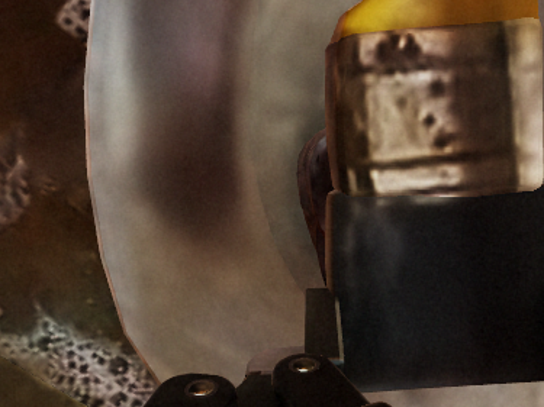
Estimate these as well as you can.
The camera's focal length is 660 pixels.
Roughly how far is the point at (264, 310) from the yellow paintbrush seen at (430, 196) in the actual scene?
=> The point at (264, 310) and the yellow paintbrush seen at (430, 196) are 13.1 centimetres apart.
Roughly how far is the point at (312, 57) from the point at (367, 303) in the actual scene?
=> The point at (312, 57) and the point at (367, 303) are 14.8 centimetres apart.
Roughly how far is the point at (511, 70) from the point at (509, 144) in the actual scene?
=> The point at (511, 70) and the point at (509, 144) are 1.7 centimetres apart.
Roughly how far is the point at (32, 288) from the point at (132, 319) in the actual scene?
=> The point at (32, 288) and the point at (132, 319) are 12.1 centimetres apart.
